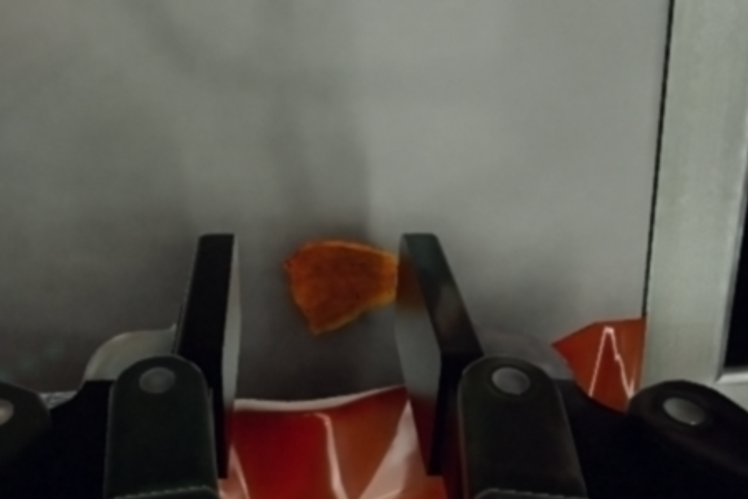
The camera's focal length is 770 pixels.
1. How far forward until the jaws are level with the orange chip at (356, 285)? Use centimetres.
~1.4 centimetres
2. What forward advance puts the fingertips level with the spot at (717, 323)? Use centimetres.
~1.4 centimetres
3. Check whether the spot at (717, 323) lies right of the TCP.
Yes
